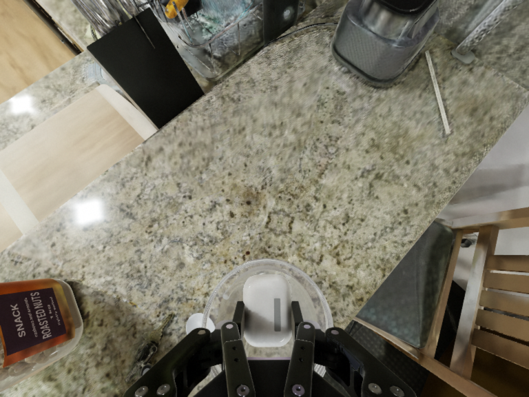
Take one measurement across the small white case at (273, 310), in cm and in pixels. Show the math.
Physical span ~ 4.1 cm
Endpoints: (244, 310), (291, 310)
Span in the image = 291 - 244 = 47 px
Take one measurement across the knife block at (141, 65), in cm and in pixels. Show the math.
Physical span ~ 13.4 cm
Endpoints: (114, 83), (174, 45)
Span in the image = sqrt((174 - 114)**2 + (83 - 45)**2) = 71 px
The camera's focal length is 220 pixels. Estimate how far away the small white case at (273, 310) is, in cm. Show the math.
Depth = focal length * physical span / span in the image = 220 * 4.1 / 47 = 19.2 cm
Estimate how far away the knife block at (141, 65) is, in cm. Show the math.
Depth = focal length * physical span / span in the image = 220 * 13.4 / 71 = 41.5 cm
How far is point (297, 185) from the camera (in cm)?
39.8
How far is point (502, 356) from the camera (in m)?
0.477
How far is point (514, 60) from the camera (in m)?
0.437
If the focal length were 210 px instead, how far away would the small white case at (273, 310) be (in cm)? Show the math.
Depth = focal length * physical span / span in the image = 210 * 4.1 / 47 = 18.3 cm
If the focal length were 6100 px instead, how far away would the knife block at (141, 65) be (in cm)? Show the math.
Depth = focal length * physical span / span in the image = 6100 * 13.4 / 71 = 1151.3 cm
